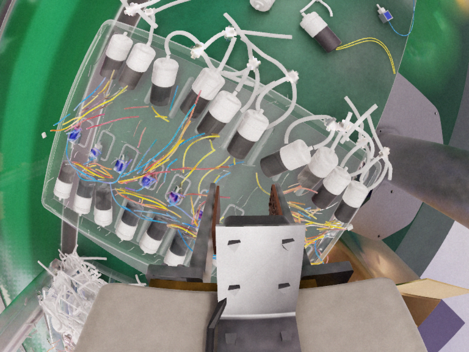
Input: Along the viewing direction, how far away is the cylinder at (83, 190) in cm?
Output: 26.7 cm
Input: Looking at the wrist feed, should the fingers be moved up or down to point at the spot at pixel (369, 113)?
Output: up
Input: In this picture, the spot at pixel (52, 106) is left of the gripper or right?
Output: left
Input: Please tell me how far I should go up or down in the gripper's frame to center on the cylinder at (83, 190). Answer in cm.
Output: down by 4.9 cm
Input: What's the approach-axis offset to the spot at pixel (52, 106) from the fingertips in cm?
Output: 13.9 cm
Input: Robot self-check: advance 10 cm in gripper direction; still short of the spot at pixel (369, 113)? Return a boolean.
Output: false
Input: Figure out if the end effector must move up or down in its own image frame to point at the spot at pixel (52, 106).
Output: up
